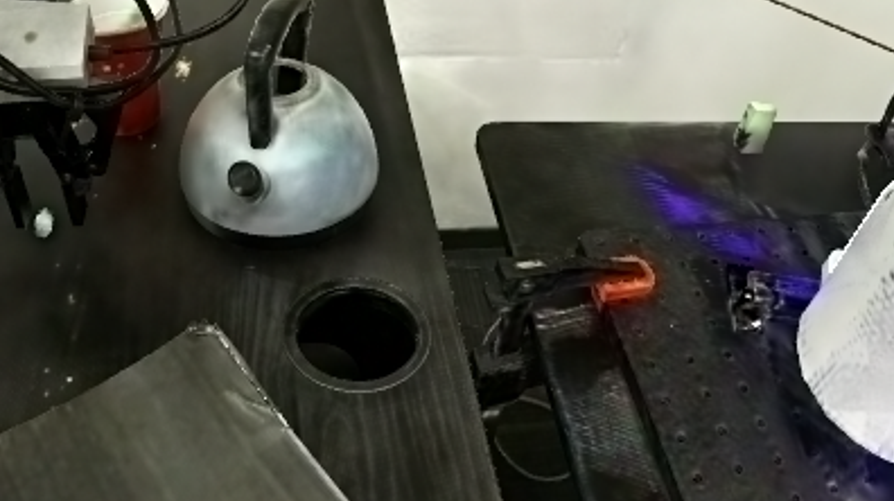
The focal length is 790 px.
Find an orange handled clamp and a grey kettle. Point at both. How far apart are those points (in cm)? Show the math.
Orange handled clamp: at (513, 373), depth ~ 48.9 cm
Grey kettle: at (287, 161), depth ~ 47.4 cm
Difference across the image ~ 19.4 cm
Depth difference = 48.9 - 47.4 = 1.5 cm
Straight-line distance = sqrt(difference across the image**2 + depth difference**2) = sqrt(19.4**2 + 1.5**2) = 19.5 cm
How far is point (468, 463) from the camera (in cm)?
39.3
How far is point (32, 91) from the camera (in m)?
0.30
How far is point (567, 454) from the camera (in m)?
0.40
